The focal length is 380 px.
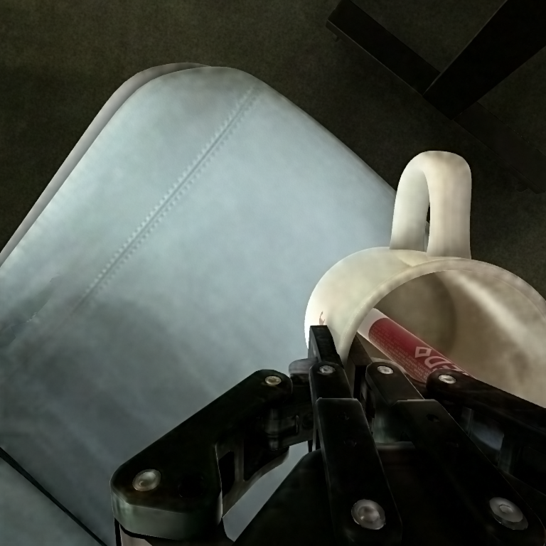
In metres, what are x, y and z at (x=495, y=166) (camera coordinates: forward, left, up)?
(0.904, -0.535, 0.255)

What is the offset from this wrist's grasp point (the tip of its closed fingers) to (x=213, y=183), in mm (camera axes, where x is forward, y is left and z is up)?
(132, 73, 105)

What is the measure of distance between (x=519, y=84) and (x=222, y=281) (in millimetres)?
963

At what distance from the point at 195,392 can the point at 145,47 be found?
891 mm

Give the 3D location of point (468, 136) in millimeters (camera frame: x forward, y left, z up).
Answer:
(826, -429, 300)

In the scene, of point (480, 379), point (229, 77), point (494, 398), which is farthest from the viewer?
point (229, 77)

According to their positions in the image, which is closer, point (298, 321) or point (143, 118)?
point (143, 118)

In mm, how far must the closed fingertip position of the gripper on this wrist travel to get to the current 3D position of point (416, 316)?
94

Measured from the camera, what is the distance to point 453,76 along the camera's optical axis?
2.284ft

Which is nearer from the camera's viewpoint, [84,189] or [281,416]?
[281,416]

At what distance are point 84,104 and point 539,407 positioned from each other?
1060 millimetres

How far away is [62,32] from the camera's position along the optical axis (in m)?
0.899

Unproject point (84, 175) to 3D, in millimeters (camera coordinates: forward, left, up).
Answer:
(269, 135, 69)

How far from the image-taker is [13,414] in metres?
0.331

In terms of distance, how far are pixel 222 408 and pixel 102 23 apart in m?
1.087

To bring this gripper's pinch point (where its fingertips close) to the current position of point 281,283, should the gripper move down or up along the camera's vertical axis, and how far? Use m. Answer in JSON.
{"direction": "up", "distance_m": 0.024}

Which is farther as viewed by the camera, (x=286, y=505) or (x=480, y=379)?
(x=480, y=379)

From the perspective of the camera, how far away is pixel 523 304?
146 mm

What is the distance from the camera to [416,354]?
0.593ft

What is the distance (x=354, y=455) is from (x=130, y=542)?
0.049 metres

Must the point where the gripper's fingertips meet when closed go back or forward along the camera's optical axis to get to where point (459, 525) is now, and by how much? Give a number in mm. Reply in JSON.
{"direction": "back", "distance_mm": 97}

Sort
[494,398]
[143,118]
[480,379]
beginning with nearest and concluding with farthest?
[494,398]
[480,379]
[143,118]

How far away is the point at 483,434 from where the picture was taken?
0.382 ft

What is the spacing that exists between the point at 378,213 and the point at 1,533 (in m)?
0.404

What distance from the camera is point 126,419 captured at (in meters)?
0.333

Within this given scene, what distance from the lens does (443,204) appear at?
0.149 metres

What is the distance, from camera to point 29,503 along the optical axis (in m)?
0.333
